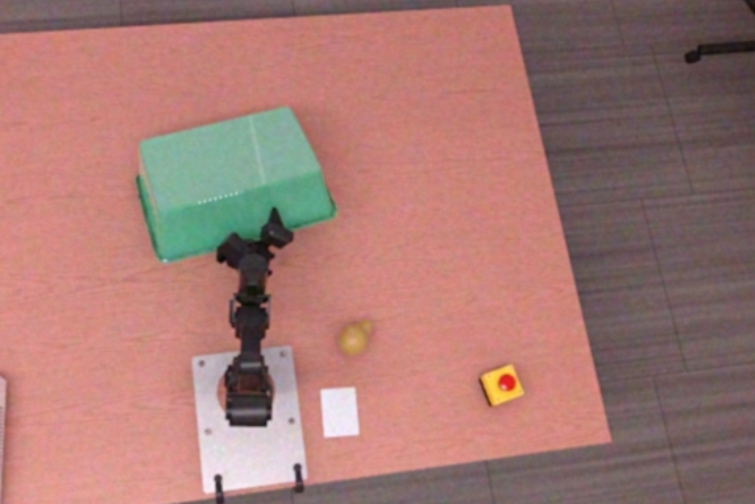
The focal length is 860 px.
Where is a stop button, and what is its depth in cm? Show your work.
Pixel: (507, 380)
Opposite edges: (494, 370), (506, 400)
Apparent span = sqrt((506 - 494)^2 + (400 - 370)^2) = 32 px
Physical span: about 6.9 cm
Distance = focal length * physical span / apparent span = 860 * 6.9 / 32 = 185.4 cm
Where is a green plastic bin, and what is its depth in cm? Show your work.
Pixel: (261, 153)
Opposite edges: (141, 205), (317, 161)
Apparent span = sqrt((317 - 141)^2 + (205 - 161)^2) = 181 px
Physical span: about 41.2 cm
Distance = focal length * physical span / apparent span = 860 * 41.2 / 181 = 195.8 cm
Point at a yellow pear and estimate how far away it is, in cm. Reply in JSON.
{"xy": [352, 335], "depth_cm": 188.0}
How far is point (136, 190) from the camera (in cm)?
199.9
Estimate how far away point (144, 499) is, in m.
1.784
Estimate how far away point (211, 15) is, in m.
3.018
